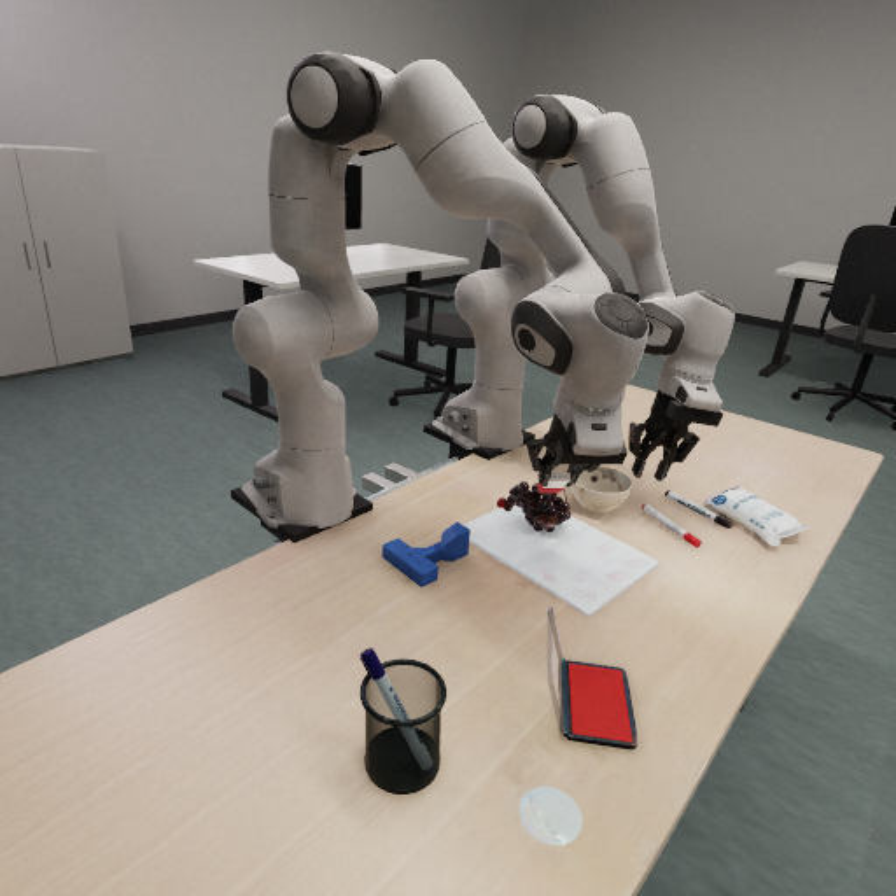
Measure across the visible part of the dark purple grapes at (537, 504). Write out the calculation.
Physical size ≈ 10.7 cm
Opposite edges: (512, 488), (563, 521)
Size in the image = √((563 − 512)² + (521 − 488)²) = 61 px
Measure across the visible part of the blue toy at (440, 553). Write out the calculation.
Physical size ≈ 12.7 cm
Opposite edges: (395, 566), (468, 546)
Size in the image = √((468 − 395)² + (566 − 546)²) = 76 px
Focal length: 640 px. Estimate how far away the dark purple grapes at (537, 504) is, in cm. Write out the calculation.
Distance from the camera = focal length × physical size / size in the image = 640 × 10.7 / 61 = 112.3 cm
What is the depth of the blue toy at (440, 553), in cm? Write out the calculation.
Distance from the camera = focal length × physical size / size in the image = 640 × 12.7 / 76 = 106.9 cm
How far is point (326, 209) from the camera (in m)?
0.91
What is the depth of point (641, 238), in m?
1.17
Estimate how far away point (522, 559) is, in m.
1.07
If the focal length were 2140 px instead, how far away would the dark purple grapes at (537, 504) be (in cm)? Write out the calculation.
Distance from the camera = focal length × physical size / size in the image = 2140 × 10.7 / 61 = 375.4 cm
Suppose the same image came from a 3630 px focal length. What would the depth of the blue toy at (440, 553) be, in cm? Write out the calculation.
Distance from the camera = focal length × physical size / size in the image = 3630 × 12.7 / 76 = 606.6 cm
